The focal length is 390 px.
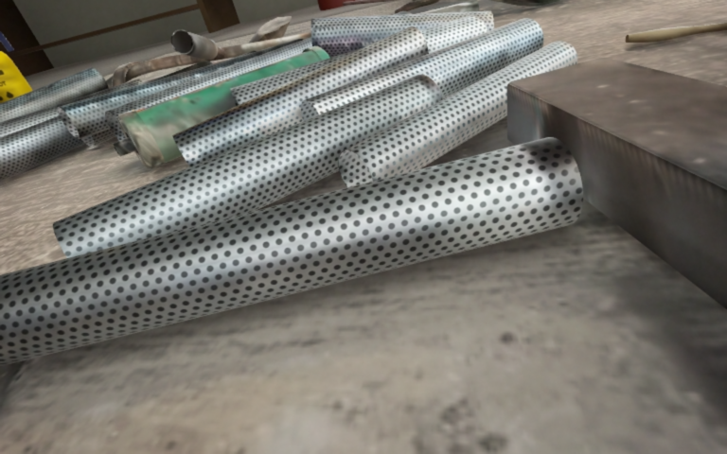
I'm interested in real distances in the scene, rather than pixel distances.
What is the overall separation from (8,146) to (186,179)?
1.337ft

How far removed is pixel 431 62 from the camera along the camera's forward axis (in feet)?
1.119

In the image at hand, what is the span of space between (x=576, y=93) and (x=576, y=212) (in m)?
0.083

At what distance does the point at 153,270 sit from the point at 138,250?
1.4 centimetres

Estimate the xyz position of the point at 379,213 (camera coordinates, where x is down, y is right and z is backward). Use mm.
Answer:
(-5, 6, -157)

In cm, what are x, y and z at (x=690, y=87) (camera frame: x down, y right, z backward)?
(-6.4, 15.1, -18.0)

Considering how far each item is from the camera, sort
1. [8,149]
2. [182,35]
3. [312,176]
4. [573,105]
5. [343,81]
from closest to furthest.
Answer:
[573,105]
[312,176]
[343,81]
[8,149]
[182,35]

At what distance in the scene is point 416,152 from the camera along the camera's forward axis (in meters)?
0.236

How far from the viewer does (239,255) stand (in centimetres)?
15.7

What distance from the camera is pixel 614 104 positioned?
7.26 inches

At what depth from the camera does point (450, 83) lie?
0.351m

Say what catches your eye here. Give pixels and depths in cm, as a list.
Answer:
- perforated tube (133, 291): 15.8 cm

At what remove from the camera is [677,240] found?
14.1cm

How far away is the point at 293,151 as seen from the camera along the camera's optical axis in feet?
0.813

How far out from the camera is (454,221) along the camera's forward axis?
0.157 metres

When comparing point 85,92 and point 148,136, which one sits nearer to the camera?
point 148,136

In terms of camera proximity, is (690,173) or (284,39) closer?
(690,173)

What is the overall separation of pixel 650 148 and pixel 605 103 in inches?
2.04
